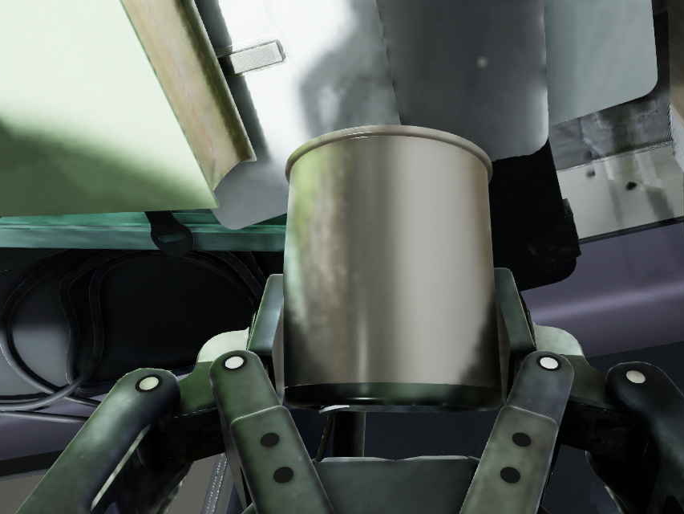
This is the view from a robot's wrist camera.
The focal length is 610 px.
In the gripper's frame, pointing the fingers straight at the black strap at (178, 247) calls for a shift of 105 millimetres to the left and 45 millimetres down.
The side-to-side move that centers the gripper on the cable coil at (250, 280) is 85 millimetres to the left.
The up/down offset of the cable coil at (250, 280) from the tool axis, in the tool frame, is 97 millimetres down.
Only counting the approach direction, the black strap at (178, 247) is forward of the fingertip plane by 105 millimetres.
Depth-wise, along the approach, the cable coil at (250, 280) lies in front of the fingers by 155 millimetres.
